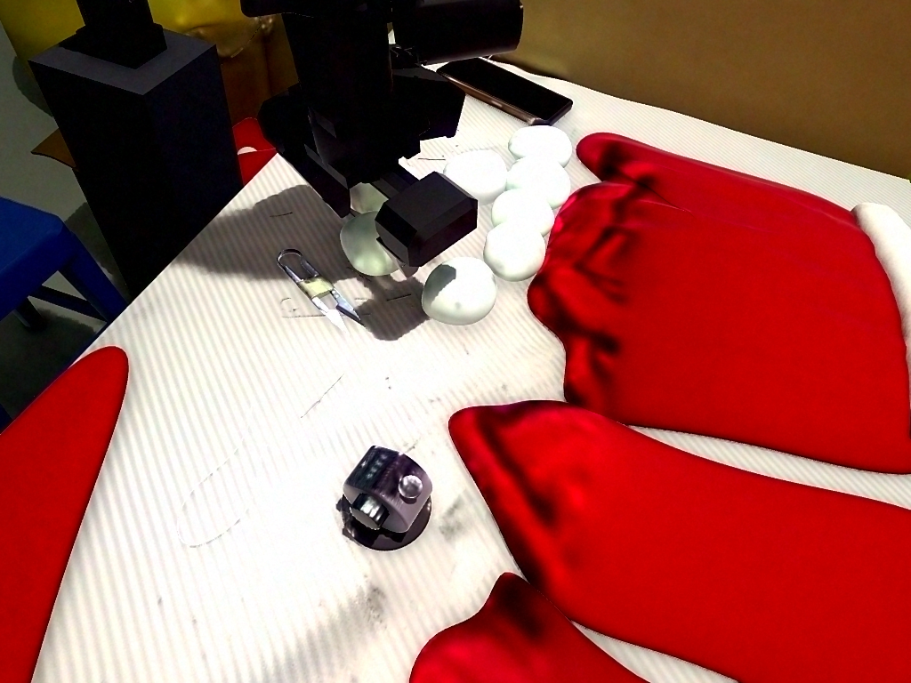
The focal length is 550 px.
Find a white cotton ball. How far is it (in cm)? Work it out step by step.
Position in the image: (476, 295)
Edges: (422, 291), (497, 291)
Apparent size = 497 - 422 = 75 px
Physical size ≈ 5.9 cm
Distance from the camera = focal length · physical size / apparent size = 550 · 5.9 / 75 = 43.3 cm
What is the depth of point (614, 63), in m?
0.717
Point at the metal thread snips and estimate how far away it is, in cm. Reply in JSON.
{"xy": [318, 288], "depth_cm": 44.7}
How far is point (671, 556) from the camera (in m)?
0.340
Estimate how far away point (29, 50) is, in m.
1.343
